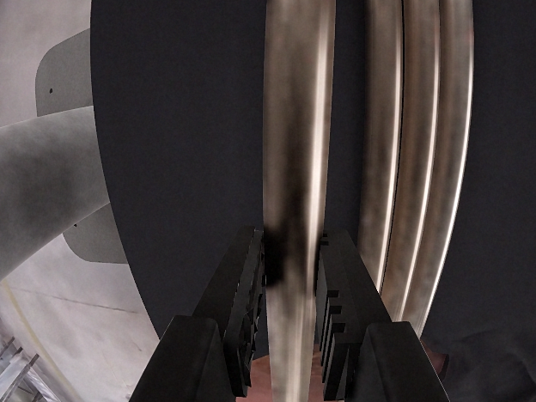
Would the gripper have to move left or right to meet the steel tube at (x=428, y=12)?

Right

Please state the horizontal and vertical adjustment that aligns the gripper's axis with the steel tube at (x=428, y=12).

Right by 4.8 centimetres; up by 7.8 centimetres

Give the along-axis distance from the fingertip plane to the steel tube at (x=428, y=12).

3.7 centimetres

